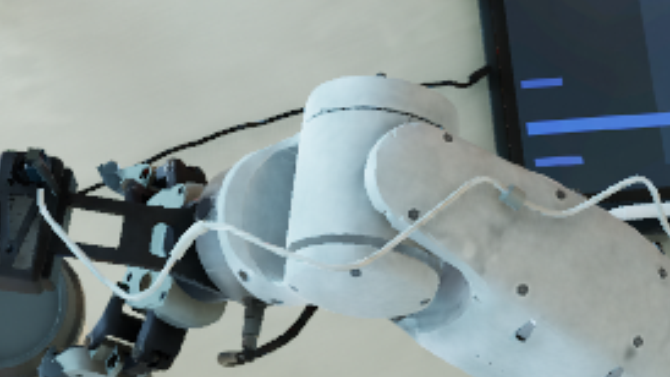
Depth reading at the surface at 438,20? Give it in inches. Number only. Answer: 48.6
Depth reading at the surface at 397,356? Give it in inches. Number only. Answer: 44.9
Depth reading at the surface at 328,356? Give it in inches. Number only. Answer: 45.0
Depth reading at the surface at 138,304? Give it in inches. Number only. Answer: 35.6
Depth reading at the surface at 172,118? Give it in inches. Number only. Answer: 47.8
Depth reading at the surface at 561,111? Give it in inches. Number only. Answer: 46.7
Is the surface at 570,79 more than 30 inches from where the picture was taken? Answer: Yes
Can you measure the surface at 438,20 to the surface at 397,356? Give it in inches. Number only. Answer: 10.1
